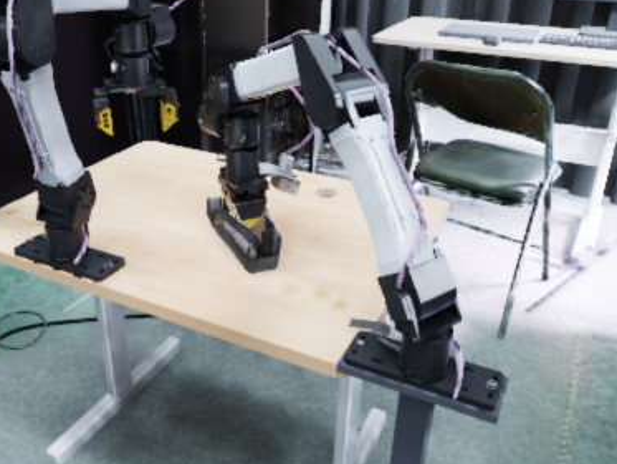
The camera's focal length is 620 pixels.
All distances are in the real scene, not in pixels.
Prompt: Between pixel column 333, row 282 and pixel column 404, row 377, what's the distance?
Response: 252 mm.

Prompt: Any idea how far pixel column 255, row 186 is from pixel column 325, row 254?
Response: 184 mm.

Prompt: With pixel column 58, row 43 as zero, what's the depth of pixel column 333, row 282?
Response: -1159 mm.

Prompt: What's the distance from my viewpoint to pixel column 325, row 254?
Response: 1102 mm.

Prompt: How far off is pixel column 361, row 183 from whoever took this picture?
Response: 787 mm.

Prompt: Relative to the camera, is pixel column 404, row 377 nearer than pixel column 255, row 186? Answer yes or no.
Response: Yes.

